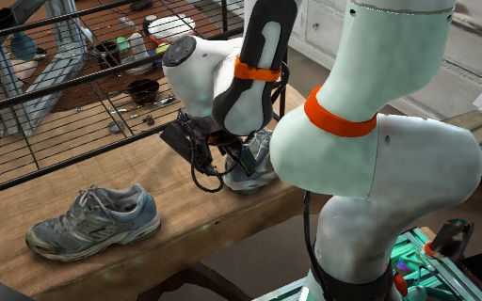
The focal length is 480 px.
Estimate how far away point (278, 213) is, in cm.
113.8
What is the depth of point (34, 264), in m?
0.966
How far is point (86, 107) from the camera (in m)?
1.373
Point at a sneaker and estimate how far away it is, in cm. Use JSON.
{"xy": [95, 229], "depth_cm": 95.2}
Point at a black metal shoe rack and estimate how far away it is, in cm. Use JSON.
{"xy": [90, 10], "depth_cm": 112.9}
